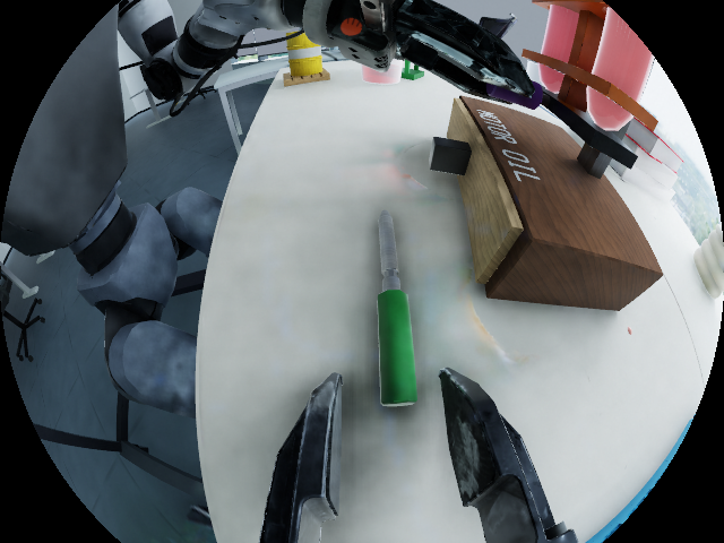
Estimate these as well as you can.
**Of pixel [566, 421] and the pallet at pixel [287, 80], which has the smaller depth? Answer in a sentence.**
Pixel [566, 421] is nearer the lens.

**So which is further, the dark brown block at pixel [569, 231] or pixel [377, 197]? Answer in a sentence.**
My answer is pixel [377, 197].

**How far back from the lens is the green grey rod at pixel [391, 329]? A rough figure will do. Answer in a sentence.**
It's roughly 9 centimeters from the lens.

**Is pixel [399, 119] further away from the camera than pixel [332, 41]? Reply YES or NO.**
YES

